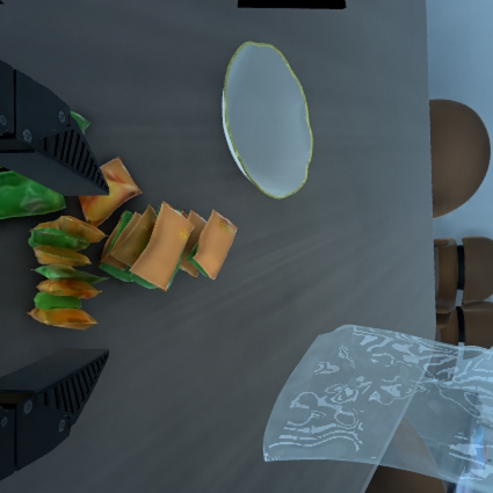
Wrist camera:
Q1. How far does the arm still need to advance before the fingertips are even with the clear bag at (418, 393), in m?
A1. 0.117m

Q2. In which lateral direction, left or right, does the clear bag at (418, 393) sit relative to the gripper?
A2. right

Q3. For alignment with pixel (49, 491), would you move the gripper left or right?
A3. left

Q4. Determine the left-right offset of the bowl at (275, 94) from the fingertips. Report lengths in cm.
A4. 13.0cm to the right

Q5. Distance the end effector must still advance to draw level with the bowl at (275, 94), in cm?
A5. 18.4cm

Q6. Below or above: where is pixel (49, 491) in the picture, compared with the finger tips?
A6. below

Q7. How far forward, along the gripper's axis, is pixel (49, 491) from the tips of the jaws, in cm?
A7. 1.5cm

